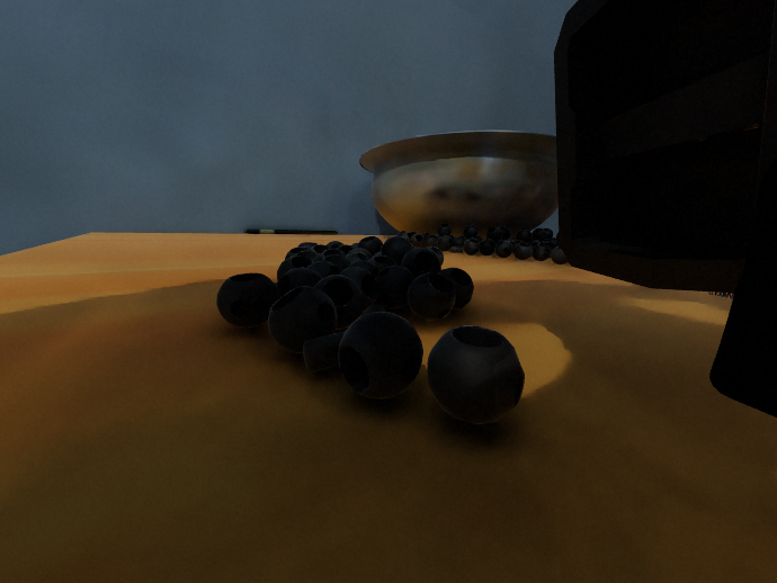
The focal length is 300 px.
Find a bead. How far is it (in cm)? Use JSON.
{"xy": [373, 352], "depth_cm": 5.5}
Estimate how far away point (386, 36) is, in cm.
52.5
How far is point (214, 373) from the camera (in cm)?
7.0
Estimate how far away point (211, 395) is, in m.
0.061
